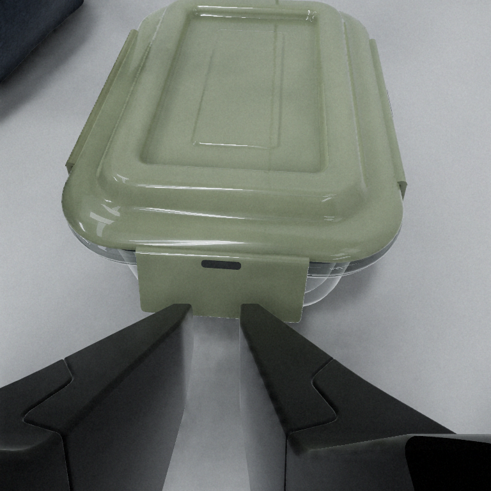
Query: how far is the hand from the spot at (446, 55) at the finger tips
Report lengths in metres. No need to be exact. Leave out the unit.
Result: 0.26
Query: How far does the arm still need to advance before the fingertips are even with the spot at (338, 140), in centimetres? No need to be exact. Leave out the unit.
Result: 4
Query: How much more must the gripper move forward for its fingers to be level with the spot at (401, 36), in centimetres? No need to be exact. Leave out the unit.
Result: 22
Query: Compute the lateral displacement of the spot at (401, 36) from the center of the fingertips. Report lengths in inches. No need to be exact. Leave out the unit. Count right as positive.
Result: 4
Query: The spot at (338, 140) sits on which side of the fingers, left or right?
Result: right
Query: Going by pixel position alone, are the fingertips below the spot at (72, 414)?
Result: no
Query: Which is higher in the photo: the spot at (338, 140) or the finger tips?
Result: the spot at (338, 140)
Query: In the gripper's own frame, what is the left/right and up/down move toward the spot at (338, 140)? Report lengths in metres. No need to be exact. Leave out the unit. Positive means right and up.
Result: 0.03, 0.04
